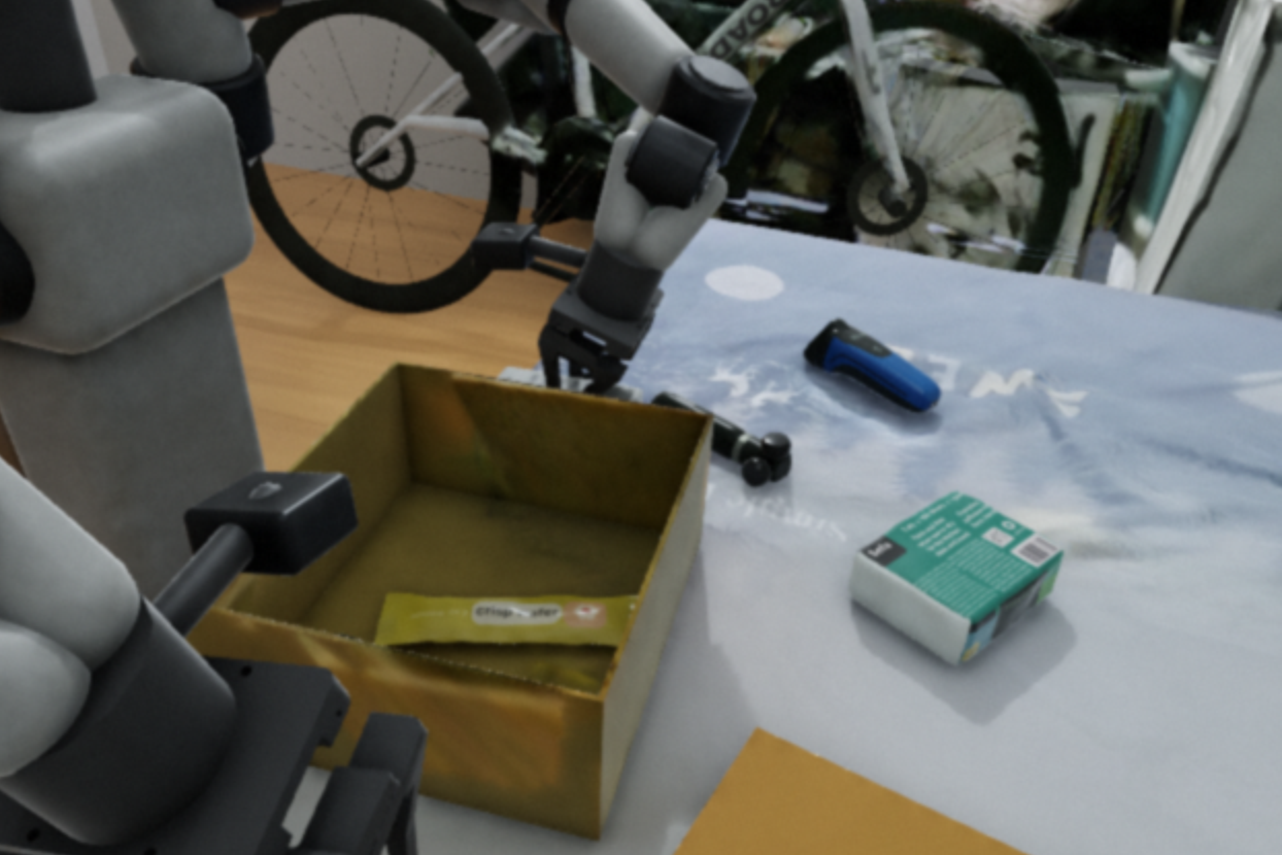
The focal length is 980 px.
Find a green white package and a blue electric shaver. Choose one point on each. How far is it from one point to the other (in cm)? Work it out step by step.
Green white package: pixel (957, 573), depth: about 67.2 cm
Blue electric shaver: pixel (916, 388), depth: about 91.0 cm
Offset in the image plane: about 16.0 cm
Depth offset = 91.0 - 67.2 = 23.8 cm
Total distance = sqrt(offset in the image plane^2 + depth offset^2) = sqrt(16.0^2 + 23.8^2) = 28.7 cm
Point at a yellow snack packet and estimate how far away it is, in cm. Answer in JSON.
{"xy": [559, 623], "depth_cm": 65.4}
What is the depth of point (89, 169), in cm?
58.5
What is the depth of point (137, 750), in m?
0.25
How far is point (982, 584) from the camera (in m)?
0.66
